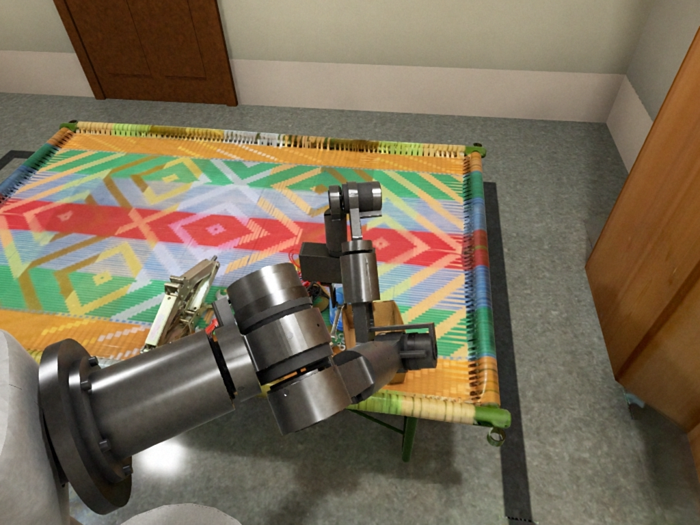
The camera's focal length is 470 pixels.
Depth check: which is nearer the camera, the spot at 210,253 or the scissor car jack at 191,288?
the scissor car jack at 191,288
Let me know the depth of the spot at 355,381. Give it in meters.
0.59 m
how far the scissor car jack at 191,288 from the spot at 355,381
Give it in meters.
0.81 m
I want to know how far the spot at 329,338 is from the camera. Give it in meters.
0.53 m
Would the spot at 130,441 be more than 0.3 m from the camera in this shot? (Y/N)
Y
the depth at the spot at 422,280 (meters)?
1.43 m
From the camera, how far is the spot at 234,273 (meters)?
1.47 m
